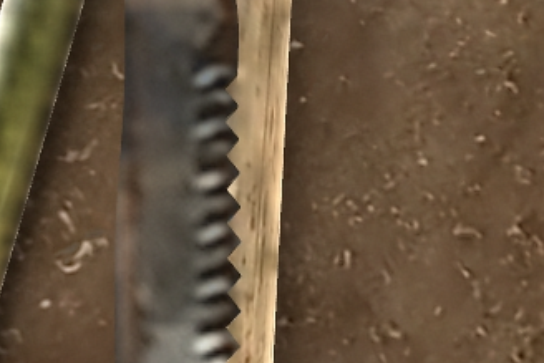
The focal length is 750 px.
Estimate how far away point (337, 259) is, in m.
0.262
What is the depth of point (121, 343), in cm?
11.7
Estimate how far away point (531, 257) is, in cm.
25.7
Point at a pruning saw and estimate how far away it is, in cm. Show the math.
Pixel: (155, 189)
Edges: (114, 267), (236, 268)
Apparent size = √((236 − 114)² + (268 − 267)²) = 122 px
Actual size ≈ 1.9 cm
Distance = focal length × actual size / apparent size = 750 × 1.9 / 122 = 11.7 cm
